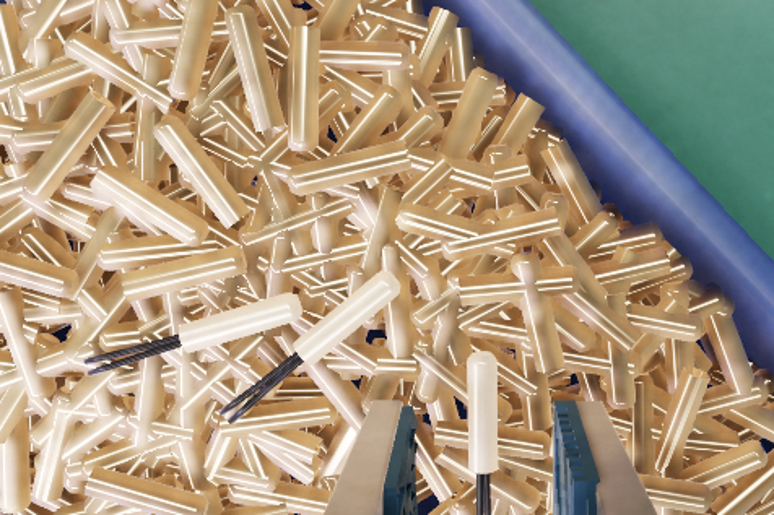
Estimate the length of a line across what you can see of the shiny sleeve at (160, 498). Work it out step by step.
Real size ≈ 2.4 cm
Opposite edges: (88, 479), (206, 511)
Size in pixels = sqrt((206 - 88)^2 + (511 - 479)^2) = 122 px
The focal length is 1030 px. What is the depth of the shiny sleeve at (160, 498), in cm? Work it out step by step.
Distance = focal length * real size / size in pixels = 1030 * 2.4 / 122 = 20.3 cm
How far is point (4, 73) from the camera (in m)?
0.20
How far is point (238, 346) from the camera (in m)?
0.20
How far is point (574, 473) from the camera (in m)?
0.16
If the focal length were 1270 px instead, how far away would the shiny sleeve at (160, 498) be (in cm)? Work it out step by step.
Distance = focal length * real size / size in pixels = 1270 * 2.4 / 122 = 25.0 cm
